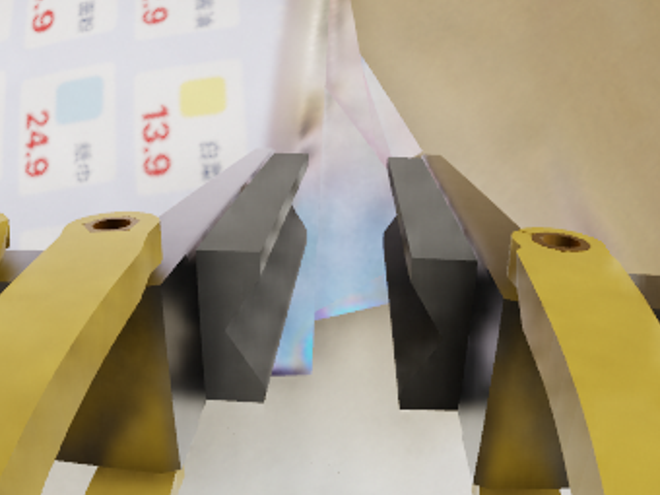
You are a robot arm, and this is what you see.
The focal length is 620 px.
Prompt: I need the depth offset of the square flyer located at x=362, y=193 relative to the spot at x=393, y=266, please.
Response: ~46 mm

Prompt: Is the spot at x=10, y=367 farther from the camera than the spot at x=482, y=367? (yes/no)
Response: no

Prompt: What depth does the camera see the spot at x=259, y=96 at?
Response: ~160 mm

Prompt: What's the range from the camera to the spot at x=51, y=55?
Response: ~163 mm

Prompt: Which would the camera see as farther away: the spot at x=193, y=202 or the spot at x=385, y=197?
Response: the spot at x=385, y=197

